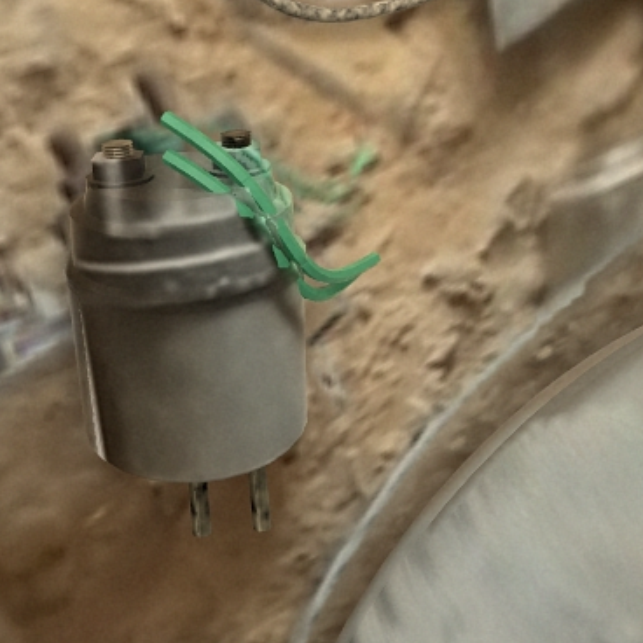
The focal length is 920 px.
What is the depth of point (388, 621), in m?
0.291
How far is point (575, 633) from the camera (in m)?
0.244
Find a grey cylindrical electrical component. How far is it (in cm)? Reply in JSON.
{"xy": [161, 399], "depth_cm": 21.4}
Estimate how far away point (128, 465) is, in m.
0.226
